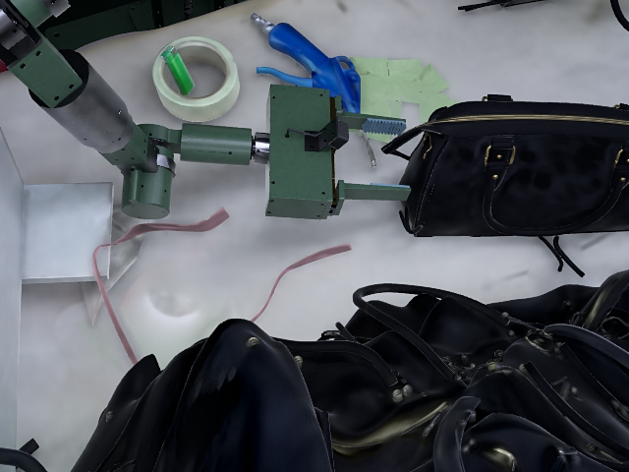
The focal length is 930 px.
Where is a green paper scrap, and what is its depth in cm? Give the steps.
Pixel: (399, 84)
Edges: (388, 87), (420, 91)
Size in pixels = sqrt((420 - 388)^2 + (91 - 87)^2) = 32 px
Actual size ≈ 4.4 cm
Distance = focal length * actual size / size in pixels = 930 * 4.4 / 32 = 127.9 cm
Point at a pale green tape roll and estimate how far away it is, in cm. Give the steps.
Pixel: (205, 105)
Edges: (183, 37), (210, 119)
Size in pixels = sqrt((210 - 183)^2 + (119 - 37)^2) = 86 px
Actual size ≈ 11.1 cm
Distance = focal length * actual size / size in pixels = 930 * 11.1 / 86 = 120.0 cm
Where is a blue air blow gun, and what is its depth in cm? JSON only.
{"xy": [290, 43], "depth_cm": 126.1}
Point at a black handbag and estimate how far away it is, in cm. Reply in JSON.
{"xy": [528, 191], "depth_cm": 109.8}
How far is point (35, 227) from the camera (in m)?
1.054
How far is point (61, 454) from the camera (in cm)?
103.6
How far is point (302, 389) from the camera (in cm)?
74.7
